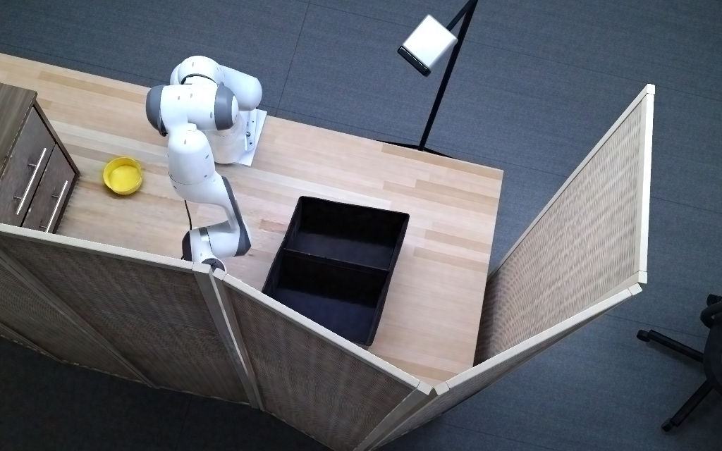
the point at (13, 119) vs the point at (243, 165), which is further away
the point at (243, 165)
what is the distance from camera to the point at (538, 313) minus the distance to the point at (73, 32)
around -1.55 metres
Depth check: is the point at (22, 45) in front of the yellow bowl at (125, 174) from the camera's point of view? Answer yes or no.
no
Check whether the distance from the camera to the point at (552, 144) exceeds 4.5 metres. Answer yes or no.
no
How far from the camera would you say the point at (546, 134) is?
around 3.44 metres
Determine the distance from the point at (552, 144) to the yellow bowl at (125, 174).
around 1.96 metres
